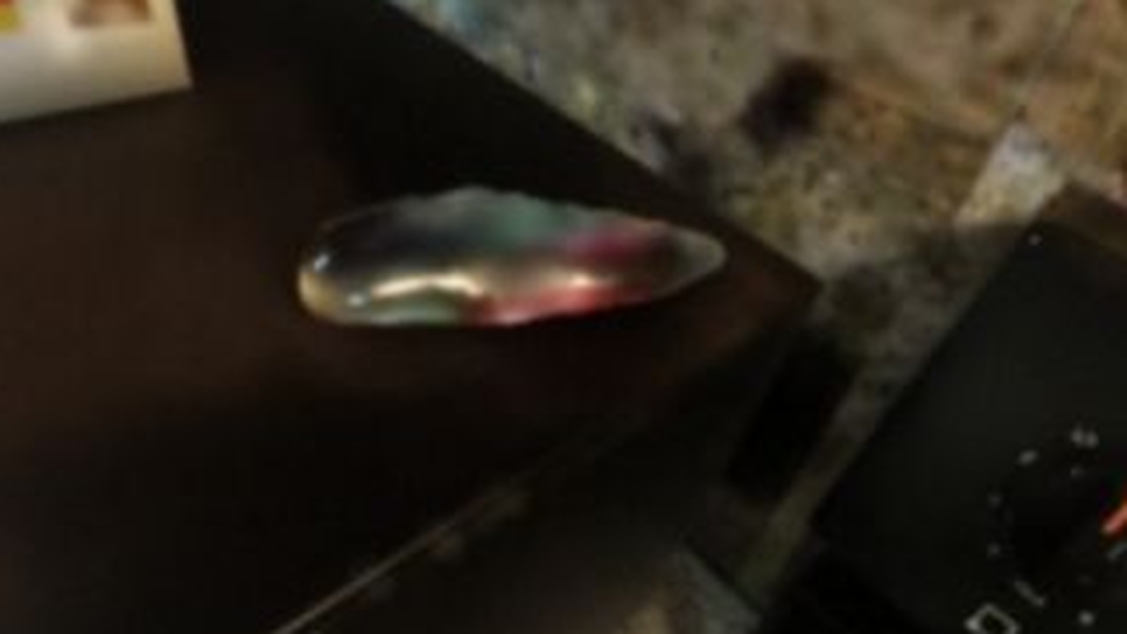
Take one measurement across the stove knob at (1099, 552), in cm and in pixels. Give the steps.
Physical size ≈ 4.7 cm
Edges: (1099, 459), (1099, 605)
Apparent size = 605 − 459 = 146 px
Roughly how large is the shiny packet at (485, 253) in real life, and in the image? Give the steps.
Physical size ≈ 15.4 cm
Edges: (305, 258), (720, 248)
Apparent size = √((720 − 305)² + (258 − 248)²) = 415 px
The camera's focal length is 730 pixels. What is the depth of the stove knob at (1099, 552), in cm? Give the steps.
Depth = focal length × physical size ÷ apparent size = 730 × 4.7 ÷ 146 = 23.5 cm
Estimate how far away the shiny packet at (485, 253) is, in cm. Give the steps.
Depth = focal length × physical size ÷ apparent size = 730 × 15.4 ÷ 415 = 27.1 cm
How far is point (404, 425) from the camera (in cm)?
22.3
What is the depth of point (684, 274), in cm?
27.5
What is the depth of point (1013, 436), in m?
0.250
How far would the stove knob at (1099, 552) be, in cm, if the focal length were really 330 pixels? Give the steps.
Depth = focal length × physical size ÷ apparent size = 330 × 4.7 ÷ 146 = 10.6 cm
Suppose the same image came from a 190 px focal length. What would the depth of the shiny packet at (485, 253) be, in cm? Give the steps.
Depth = focal length × physical size ÷ apparent size = 190 × 15.4 ÷ 415 = 7.1 cm
